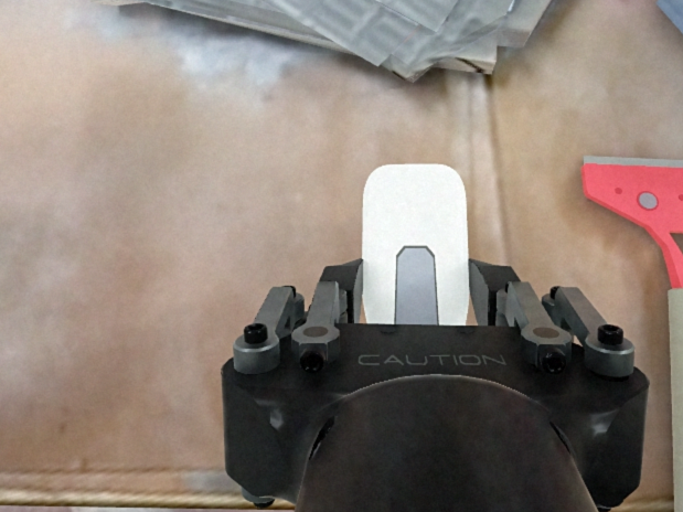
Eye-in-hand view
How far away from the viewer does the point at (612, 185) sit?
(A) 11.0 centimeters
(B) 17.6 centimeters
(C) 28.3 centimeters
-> (C)
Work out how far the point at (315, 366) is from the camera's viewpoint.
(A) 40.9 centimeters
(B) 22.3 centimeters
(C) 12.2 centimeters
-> (C)
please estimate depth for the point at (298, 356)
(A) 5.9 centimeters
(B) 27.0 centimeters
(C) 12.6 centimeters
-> (C)
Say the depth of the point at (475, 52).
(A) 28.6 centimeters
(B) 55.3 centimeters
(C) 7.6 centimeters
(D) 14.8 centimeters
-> (A)
